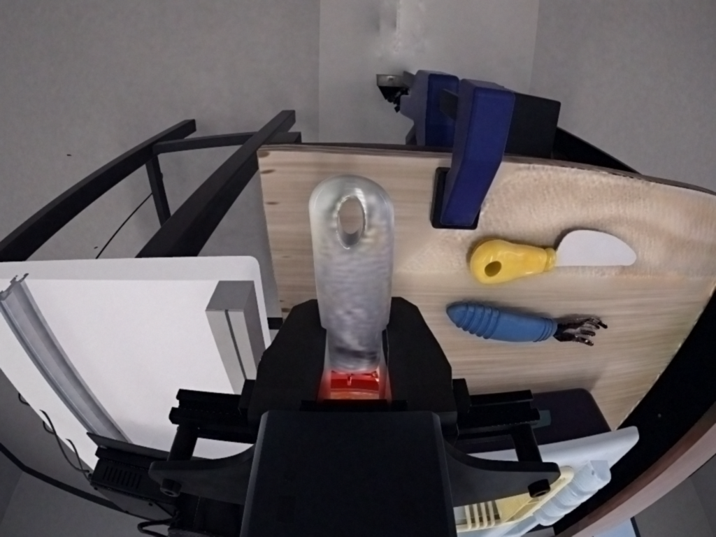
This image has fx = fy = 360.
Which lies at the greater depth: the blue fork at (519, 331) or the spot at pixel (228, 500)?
The blue fork at (519, 331) is the more distant one.

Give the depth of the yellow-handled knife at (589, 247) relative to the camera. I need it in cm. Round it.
20 cm.

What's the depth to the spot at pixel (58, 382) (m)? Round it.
That's 0.26 m.

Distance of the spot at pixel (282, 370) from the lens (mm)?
About 88 mm.

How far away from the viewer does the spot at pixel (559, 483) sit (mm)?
Somewhere near 224 mm.

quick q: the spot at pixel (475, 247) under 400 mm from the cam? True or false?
True

